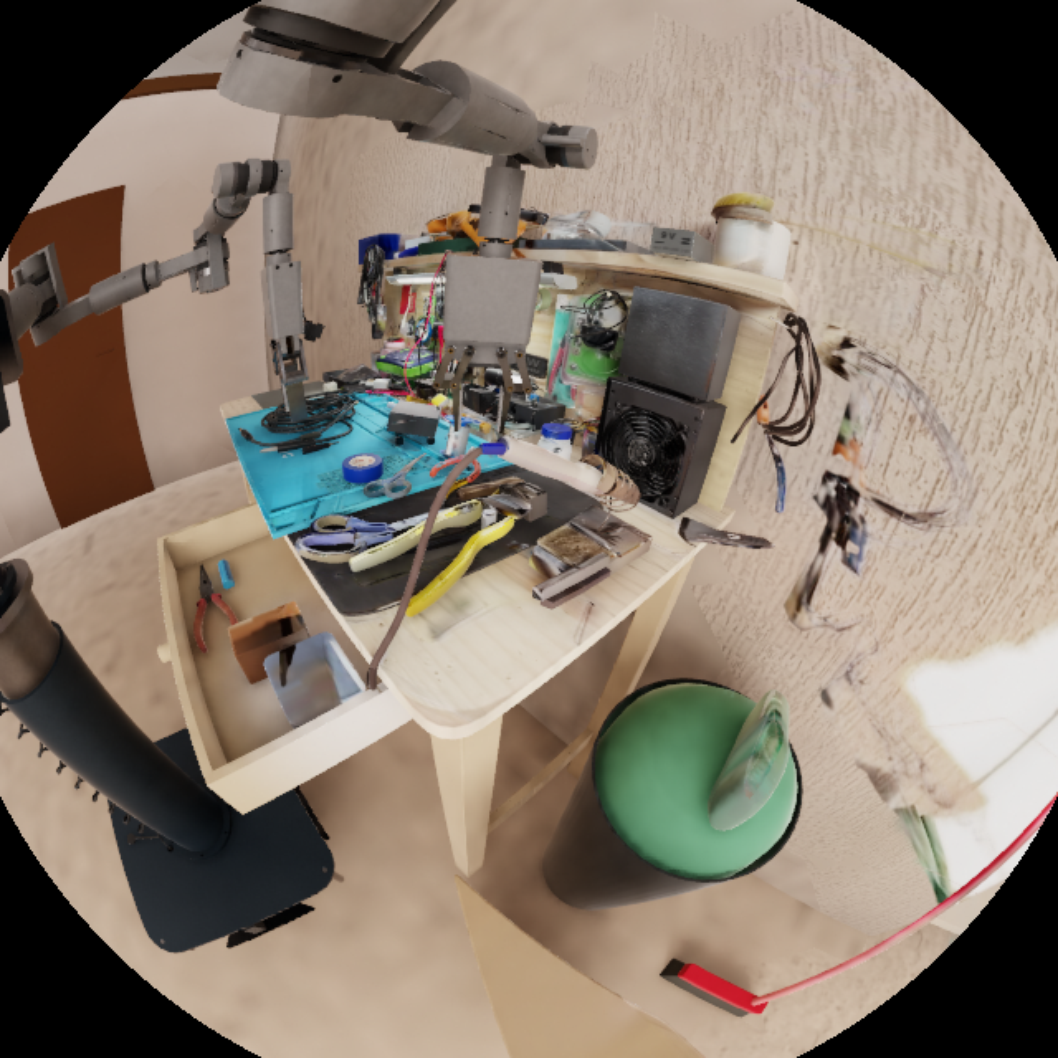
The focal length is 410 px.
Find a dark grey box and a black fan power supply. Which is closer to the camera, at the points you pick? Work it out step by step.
Dark grey box: at (696, 351), depth: about 42.2 cm
Black fan power supply: at (647, 417), depth: about 48.9 cm
Compare the depths: 42.2 < 48.9
Answer: dark grey box
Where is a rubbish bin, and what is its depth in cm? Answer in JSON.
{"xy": [719, 805], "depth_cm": 31.8}
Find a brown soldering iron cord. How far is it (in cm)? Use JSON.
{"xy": [442, 490], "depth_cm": 26.7}
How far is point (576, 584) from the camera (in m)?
0.35
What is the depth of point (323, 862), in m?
0.55
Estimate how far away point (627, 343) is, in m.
0.48
